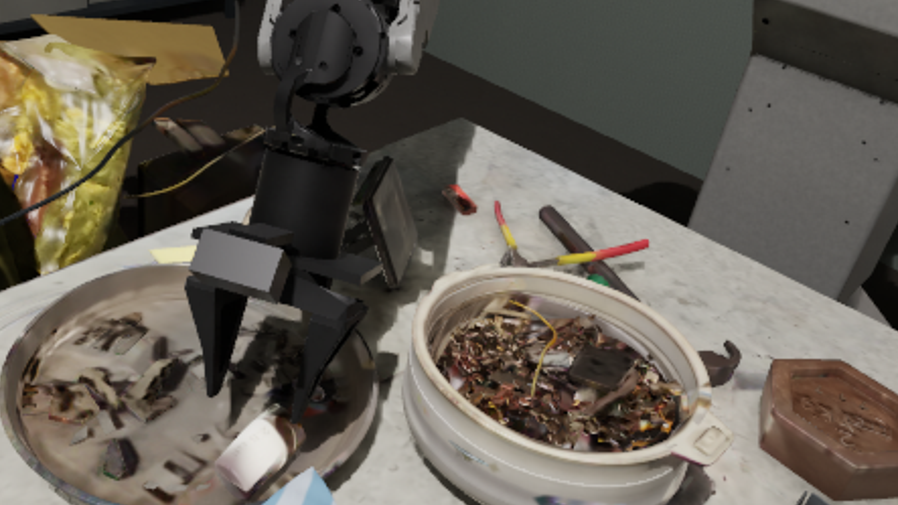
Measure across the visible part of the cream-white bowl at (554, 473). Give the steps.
True size ≈ 19.6 cm
Edge pixels: (403, 374), (729, 429)
Size in the image = √((729 − 403)² + (429 − 374)²) = 331 px
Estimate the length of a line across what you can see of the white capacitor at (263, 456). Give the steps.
True size ≈ 3.1 cm
Edge pixels: (241, 434), (277, 470)
Size in the image = √((277 − 241)² + (470 − 434)²) = 51 px
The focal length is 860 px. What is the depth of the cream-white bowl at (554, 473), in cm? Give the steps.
Distance from the camera = focal length × true size ÷ size in the image = 860 × 19.6 ÷ 331 = 50.9 cm
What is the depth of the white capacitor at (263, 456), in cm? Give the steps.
Distance from the camera = focal length × true size ÷ size in the image = 860 × 3.1 ÷ 51 = 52.3 cm
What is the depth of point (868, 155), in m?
0.894
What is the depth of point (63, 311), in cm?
62.0
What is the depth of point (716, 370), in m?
0.642
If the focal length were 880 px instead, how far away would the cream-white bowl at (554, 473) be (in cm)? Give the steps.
Distance from the camera = focal length × true size ÷ size in the image = 880 × 19.6 ÷ 331 = 52.1 cm
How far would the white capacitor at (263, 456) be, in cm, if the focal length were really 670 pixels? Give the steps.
Distance from the camera = focal length × true size ÷ size in the image = 670 × 3.1 ÷ 51 = 40.7 cm
